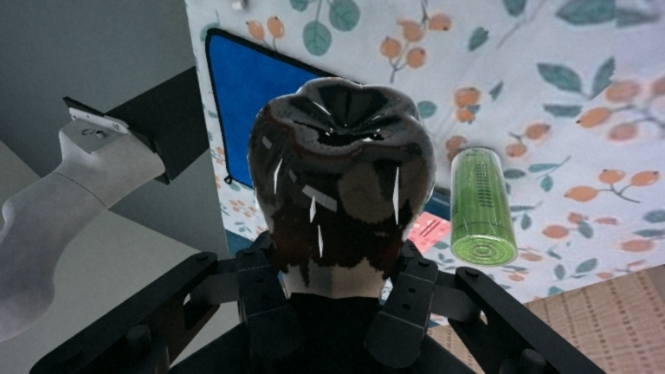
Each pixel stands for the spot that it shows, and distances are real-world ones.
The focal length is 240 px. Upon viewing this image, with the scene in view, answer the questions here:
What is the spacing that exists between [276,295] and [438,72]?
276mm

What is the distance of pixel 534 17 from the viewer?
209 millimetres

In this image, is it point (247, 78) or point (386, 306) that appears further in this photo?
point (247, 78)

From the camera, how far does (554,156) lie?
0.926 ft

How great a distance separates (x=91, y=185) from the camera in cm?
47.4

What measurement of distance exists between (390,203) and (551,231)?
427 mm

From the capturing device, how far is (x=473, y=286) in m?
0.09

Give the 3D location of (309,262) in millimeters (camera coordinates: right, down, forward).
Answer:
(-8, 25, 82)

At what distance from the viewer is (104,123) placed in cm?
53.2

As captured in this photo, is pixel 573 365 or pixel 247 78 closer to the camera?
pixel 573 365

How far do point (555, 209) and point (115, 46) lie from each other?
6.429 feet

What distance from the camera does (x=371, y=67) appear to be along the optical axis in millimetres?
282

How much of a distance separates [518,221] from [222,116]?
1.614 ft

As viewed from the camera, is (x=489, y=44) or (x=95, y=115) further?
(x=95, y=115)

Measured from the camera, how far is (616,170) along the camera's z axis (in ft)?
0.89

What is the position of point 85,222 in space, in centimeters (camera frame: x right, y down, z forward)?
(-48.1, 7.0, 47.6)

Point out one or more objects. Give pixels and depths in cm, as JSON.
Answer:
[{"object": "green cylinder", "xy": [477, 202], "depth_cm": 24.3}]

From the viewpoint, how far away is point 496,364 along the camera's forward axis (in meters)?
0.08
